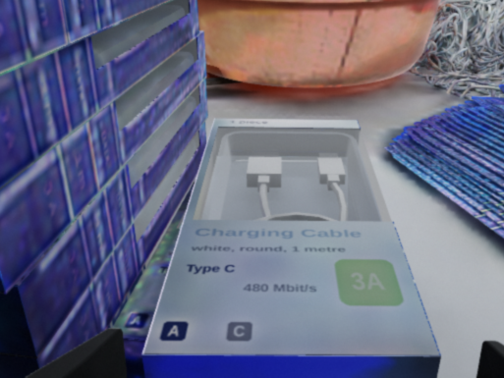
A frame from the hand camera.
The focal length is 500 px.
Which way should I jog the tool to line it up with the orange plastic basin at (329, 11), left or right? Right
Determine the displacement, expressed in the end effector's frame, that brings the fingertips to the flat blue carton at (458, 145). 0.119 m right, 0.042 m down and 0.268 m forward
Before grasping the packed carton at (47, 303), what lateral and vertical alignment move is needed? 0.058 m left and 0.007 m up
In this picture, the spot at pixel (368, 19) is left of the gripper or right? Right
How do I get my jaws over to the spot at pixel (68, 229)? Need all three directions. 0.056 m left, 0.020 m up and 0.019 m forward
